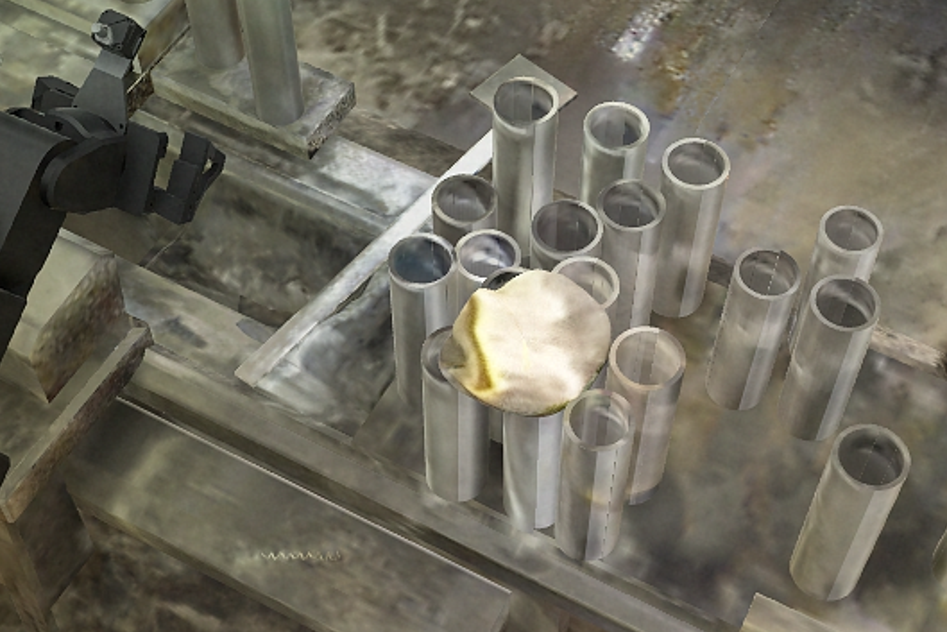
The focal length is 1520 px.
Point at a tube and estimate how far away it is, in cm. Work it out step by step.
Location: (262, 15)
Opposite edges: (245, 42), (295, 34)
Apparent size = sqrt((295 - 245)**2 + (42 - 34)**2) = 51 px
Physical size ~ 4.3 cm
Depth = focal length * physical size / apparent size = 1520 * 4.3 / 51 = 128.2 cm
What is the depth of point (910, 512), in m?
1.184
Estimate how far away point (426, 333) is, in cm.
113.2
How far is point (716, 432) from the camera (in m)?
1.220
